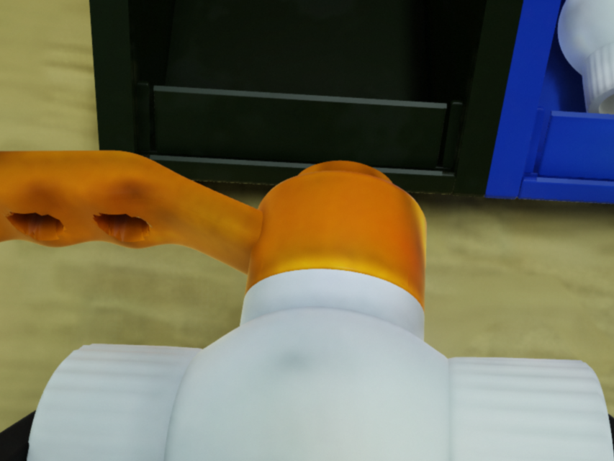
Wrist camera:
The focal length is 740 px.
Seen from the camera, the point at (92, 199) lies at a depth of 121 mm.
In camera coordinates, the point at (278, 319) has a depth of 94 mm.
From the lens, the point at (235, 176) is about 232 mm away.
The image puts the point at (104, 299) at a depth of 243 mm.
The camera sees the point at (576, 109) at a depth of 281 mm.
